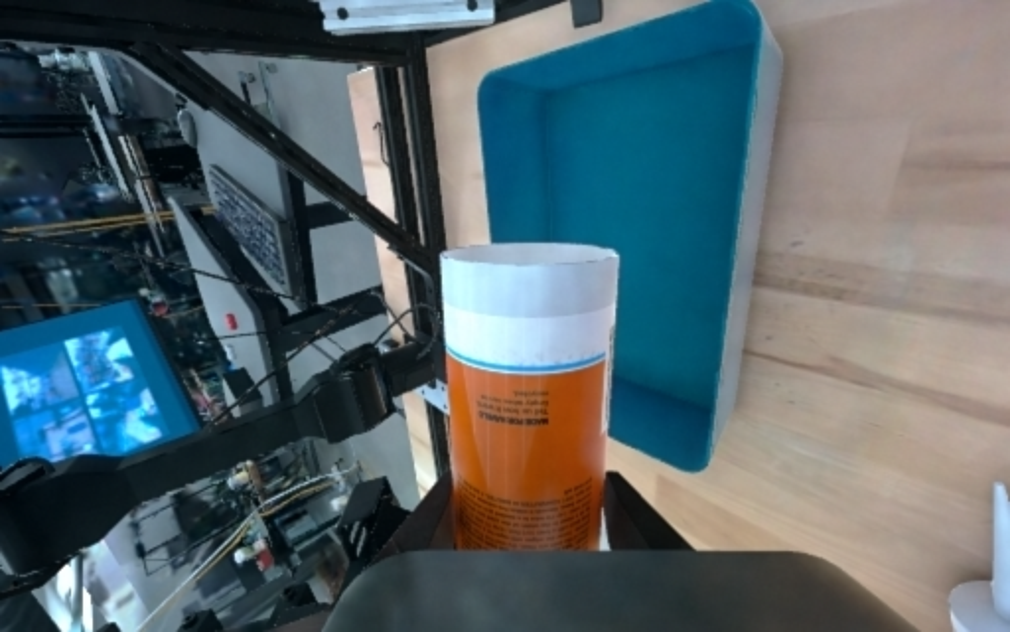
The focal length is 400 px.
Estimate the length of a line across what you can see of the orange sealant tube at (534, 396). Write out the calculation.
True size ≈ 4.4 cm
Edges: (448, 396), (609, 396)
Size in the image = 609 - 448 = 161 px
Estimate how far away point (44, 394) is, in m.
0.947
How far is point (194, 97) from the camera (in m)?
0.294
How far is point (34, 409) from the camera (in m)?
0.919
